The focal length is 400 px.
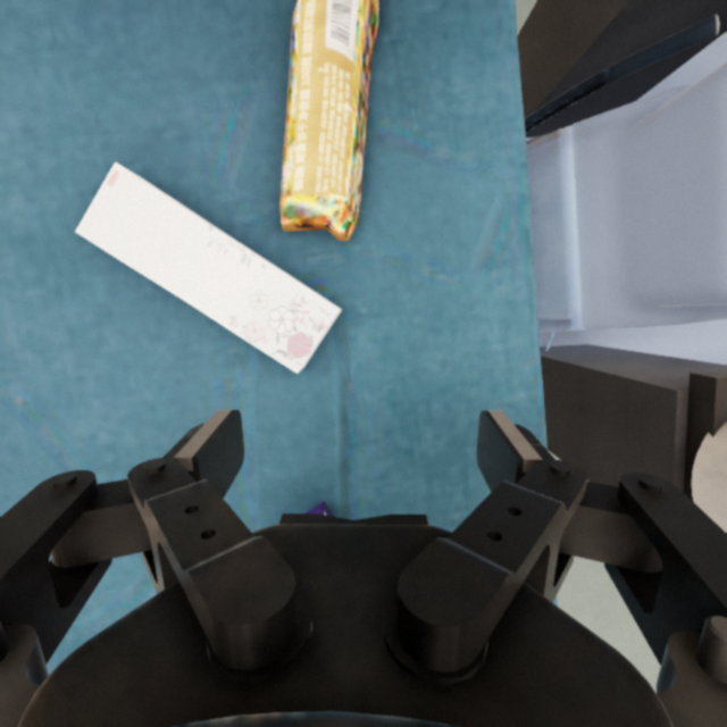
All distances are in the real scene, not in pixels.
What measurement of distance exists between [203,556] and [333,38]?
1.110 ft

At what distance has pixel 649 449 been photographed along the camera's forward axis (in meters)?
0.388

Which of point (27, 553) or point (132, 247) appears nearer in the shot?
point (27, 553)

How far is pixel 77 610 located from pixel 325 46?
34.0cm

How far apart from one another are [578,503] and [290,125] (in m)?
0.302

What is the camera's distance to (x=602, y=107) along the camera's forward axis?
0.594m

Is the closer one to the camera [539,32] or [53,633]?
[53,633]

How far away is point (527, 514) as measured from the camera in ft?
0.249

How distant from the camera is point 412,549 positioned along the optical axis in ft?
0.248

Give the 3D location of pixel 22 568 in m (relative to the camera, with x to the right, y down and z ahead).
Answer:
(-0.061, 0.037, 0.073)

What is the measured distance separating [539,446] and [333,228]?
0.244 m

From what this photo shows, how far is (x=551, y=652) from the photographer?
0.056 m

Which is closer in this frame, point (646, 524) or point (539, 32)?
point (646, 524)

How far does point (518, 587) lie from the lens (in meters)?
0.065

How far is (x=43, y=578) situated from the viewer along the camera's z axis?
0.078 m

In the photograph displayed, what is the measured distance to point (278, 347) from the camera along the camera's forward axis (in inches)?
12.02

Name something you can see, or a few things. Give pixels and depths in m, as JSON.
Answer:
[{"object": "white box", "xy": [252, 290], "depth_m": 0.300}, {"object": "golden biscuit packet", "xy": [317, 123], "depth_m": 0.288}]

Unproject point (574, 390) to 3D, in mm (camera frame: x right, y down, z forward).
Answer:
(272, 34, 523)
